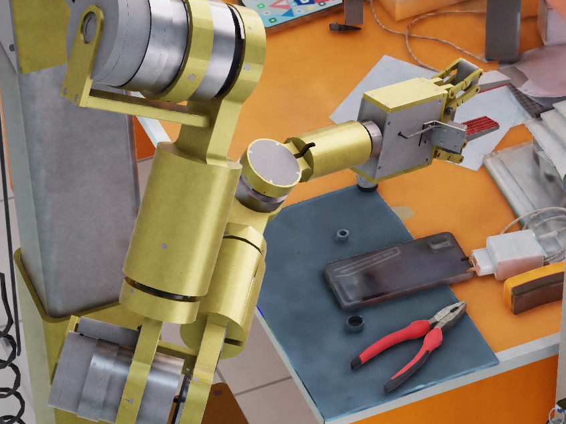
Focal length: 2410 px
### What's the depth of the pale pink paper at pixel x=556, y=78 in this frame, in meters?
It's roughly 3.03 m from the lens.

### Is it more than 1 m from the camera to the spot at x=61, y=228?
yes

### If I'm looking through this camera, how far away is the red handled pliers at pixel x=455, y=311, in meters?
2.72 m.

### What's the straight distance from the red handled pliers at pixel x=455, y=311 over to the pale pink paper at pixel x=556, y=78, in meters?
About 0.45 m.

